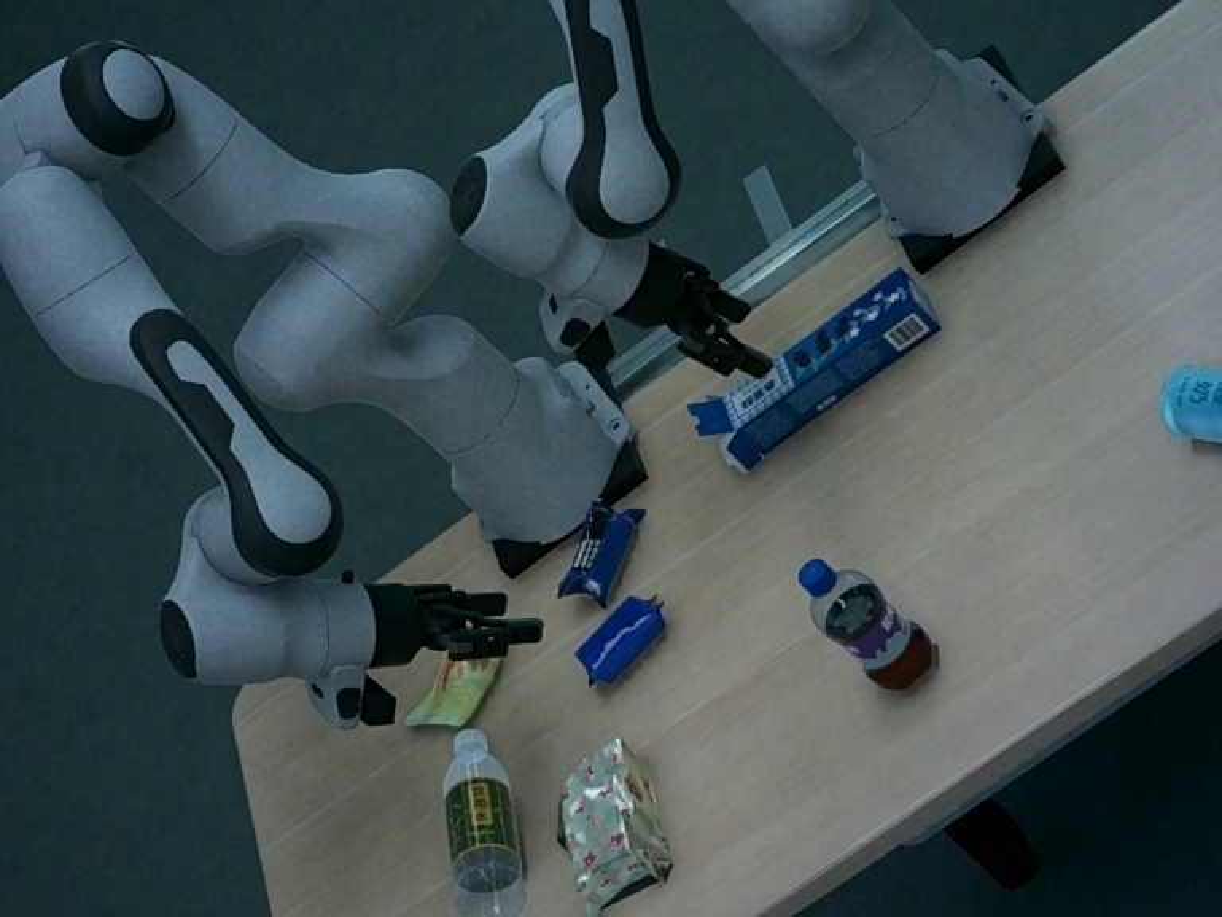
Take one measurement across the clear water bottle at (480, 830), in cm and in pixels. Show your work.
True size ≈ 6.4 cm
Edges: (447, 835), (516, 826)
Size in the image = √((516 - 447)² + (835 - 826)²) = 70 px
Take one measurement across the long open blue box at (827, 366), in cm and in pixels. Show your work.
True size ≈ 22.9 cm
Edges: (724, 434), (929, 300)
Size in the image = √((929 - 724)² + (434 - 300)²) = 245 px
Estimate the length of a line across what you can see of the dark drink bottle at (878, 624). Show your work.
True size ≈ 5.5 cm
Edges: (851, 654), (894, 608)
Size in the image = √((894 - 851)² + (654 - 608)²) = 63 px
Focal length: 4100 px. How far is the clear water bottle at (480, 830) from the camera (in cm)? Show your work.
Distance from the camera = focal length · true size / size in the image = 4100 · 6.4 / 70 = 374.9 cm
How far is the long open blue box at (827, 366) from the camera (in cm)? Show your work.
Distance from the camera = focal length · true size / size in the image = 4100 · 22.9 / 245 = 383.2 cm
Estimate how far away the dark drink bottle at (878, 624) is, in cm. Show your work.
Distance from the camera = focal length · true size / size in the image = 4100 · 5.5 / 63 = 357.9 cm
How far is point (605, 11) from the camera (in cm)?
345.7
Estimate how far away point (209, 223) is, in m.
3.710
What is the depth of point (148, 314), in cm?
352.1
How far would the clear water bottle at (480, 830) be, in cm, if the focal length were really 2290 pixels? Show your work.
Distance from the camera = focal length · true size / size in the image = 2290 · 6.4 / 70 = 209.4 cm
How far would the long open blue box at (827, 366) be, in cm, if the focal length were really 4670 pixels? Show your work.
Distance from the camera = focal length · true size / size in the image = 4670 · 22.9 / 245 = 436.5 cm
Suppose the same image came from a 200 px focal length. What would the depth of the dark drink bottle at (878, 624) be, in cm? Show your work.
Distance from the camera = focal length · true size / size in the image = 200 · 5.5 / 63 = 17.5 cm
